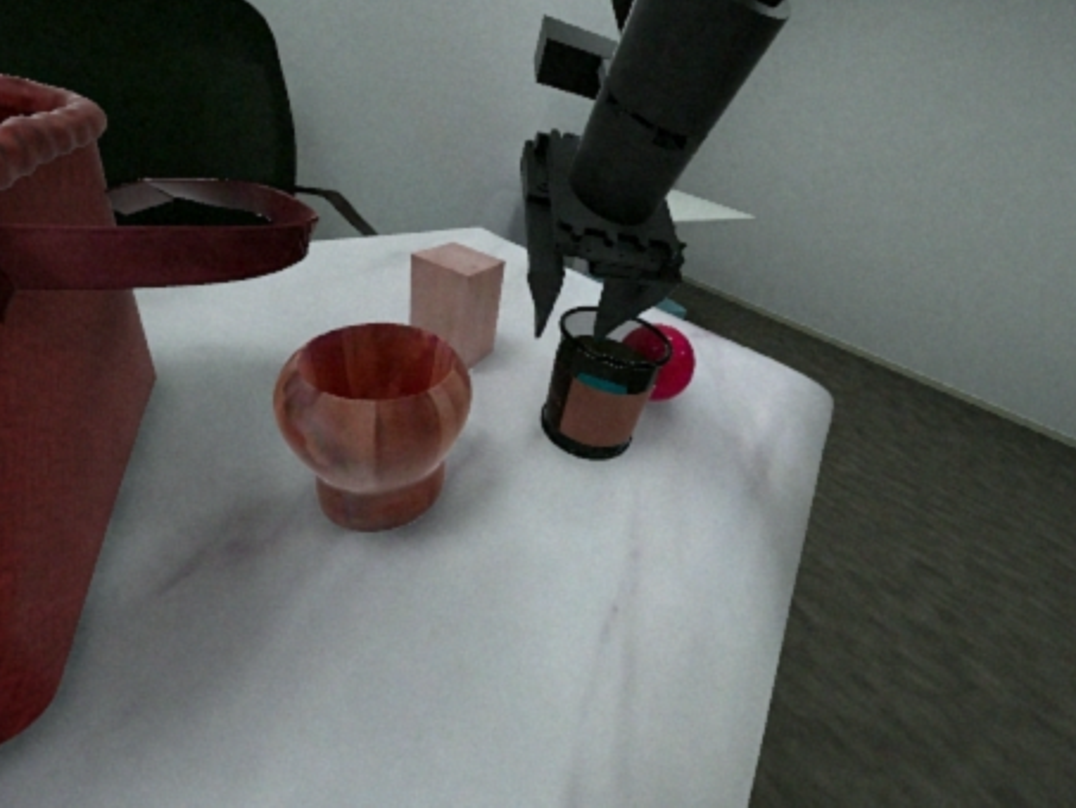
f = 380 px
- Which sits in front relative to the camera, the black pen container seen at (573, 414) or the reddish-brown rounded vessel seen at (352, 433)?
- the reddish-brown rounded vessel
- Let me know the length of the reddish-brown rounded vessel seen at (352, 433). In cm, please. Round it.
- 12 cm
